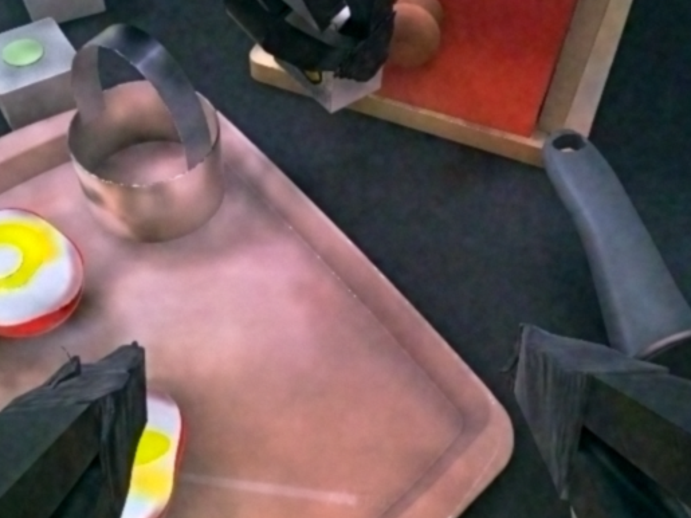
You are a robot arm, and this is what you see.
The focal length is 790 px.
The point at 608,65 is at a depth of 36.7 cm.
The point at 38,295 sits 25.0 cm from the camera.
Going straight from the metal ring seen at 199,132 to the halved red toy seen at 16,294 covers 8.2 cm.
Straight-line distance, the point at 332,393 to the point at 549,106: 14.9 cm.
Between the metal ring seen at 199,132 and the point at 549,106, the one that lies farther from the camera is the point at 549,106.
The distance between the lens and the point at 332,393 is 26.6 cm.
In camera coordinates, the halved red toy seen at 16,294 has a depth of 25.0 cm.
